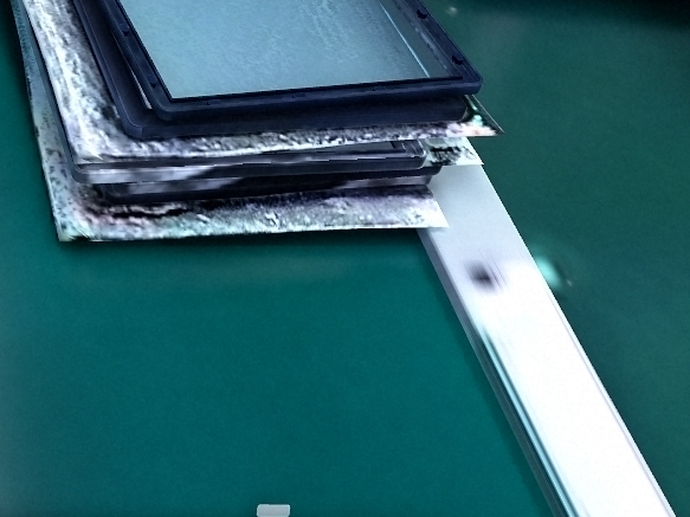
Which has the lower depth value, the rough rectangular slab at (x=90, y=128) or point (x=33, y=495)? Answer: Point (x=33, y=495)
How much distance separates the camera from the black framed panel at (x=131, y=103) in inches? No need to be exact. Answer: About 21 in
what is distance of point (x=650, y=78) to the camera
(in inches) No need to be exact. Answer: About 31 in
